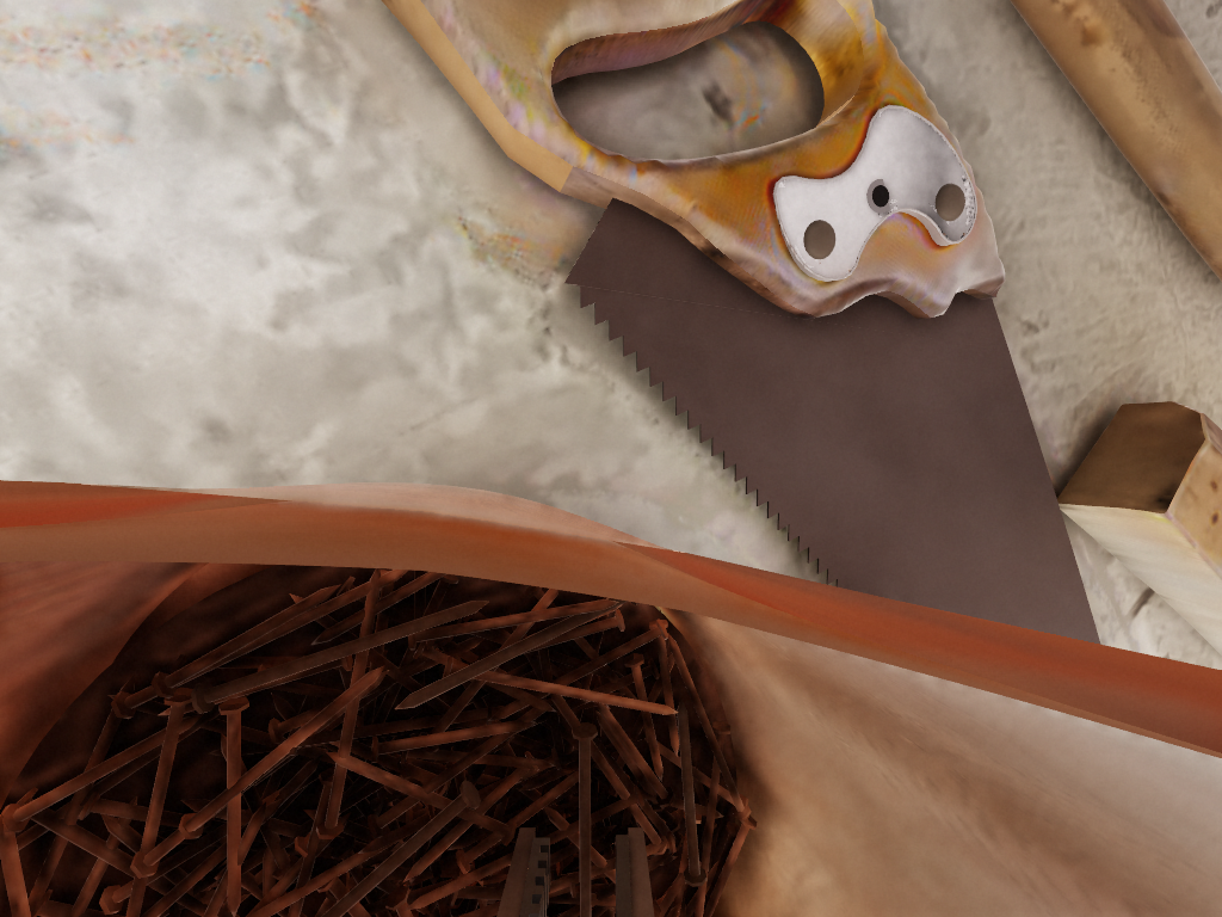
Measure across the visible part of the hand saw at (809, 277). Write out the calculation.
Actual span ≈ 12.2 cm
Edge pixels: (649, 381), (972, 173)
Span in the image = sqrt((972 - 649)^2 + (381 - 173)^2) = 384 px
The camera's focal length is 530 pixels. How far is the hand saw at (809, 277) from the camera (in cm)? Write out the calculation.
Distance = focal length * actual span / span in the image = 530 * 12.2 / 384 = 16.8 cm
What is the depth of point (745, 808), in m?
0.15
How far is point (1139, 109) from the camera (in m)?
0.20
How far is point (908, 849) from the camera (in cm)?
11.4
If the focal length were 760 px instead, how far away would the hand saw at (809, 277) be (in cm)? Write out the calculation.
Distance = focal length * actual span / span in the image = 760 * 12.2 / 384 = 24.1 cm
